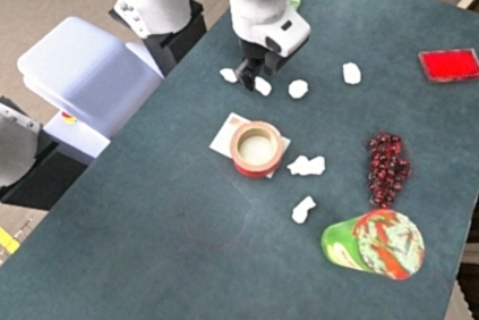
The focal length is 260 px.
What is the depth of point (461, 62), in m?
0.609
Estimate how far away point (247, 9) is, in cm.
37.6
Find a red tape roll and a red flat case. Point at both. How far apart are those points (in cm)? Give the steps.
Red tape roll: pixel (255, 128), depth ≈ 52.8 cm
Red flat case: pixel (437, 70), depth ≈ 60.3 cm
Gap in the image plane ≈ 44.9 cm
Depth gap = 60.3 - 52.8 = 7.5 cm
Total distance = √(gap in the image plane² + depth gap²) = √(44.9² + 7.5²) = 45.5 cm
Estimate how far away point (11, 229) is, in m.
1.198
